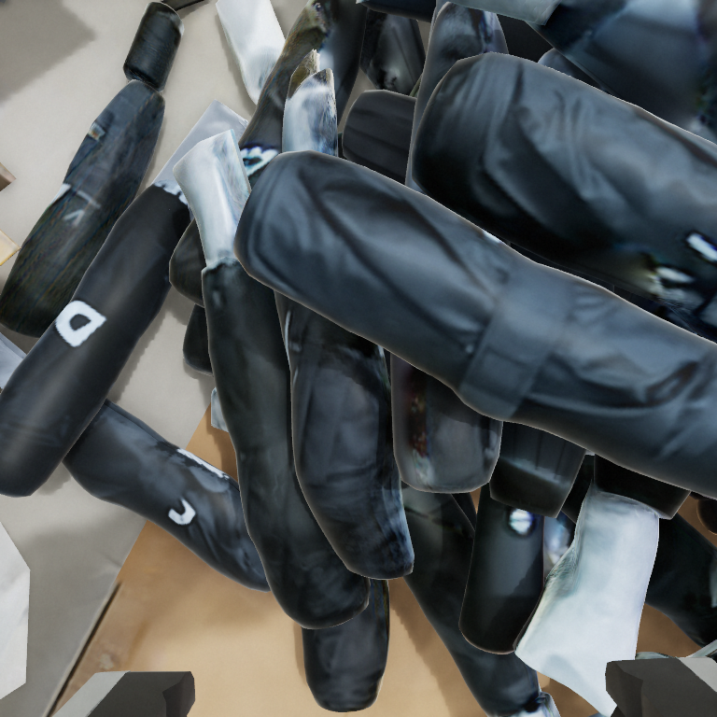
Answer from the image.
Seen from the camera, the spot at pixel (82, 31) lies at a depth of 42.3 centimeters.
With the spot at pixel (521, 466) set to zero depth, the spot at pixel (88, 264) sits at 14.8 centimeters.
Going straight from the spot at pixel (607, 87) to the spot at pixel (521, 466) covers 16.6 centimeters.
